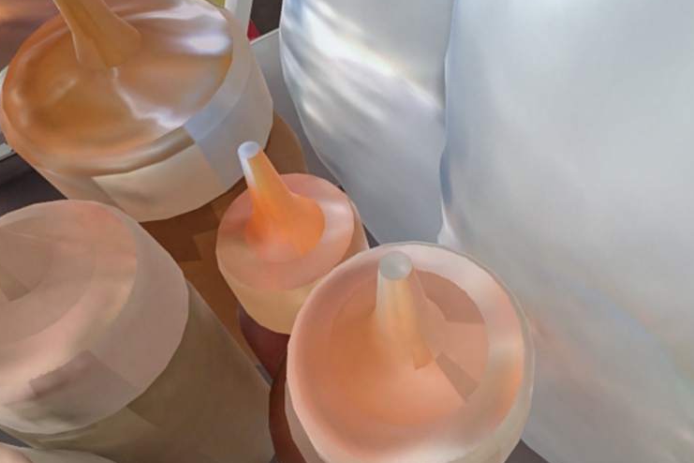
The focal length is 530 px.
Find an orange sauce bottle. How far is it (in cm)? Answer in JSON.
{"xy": [416, 430], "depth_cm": 9.5}
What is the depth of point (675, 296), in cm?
12.2
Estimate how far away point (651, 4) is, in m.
0.09
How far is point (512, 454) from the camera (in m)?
0.23
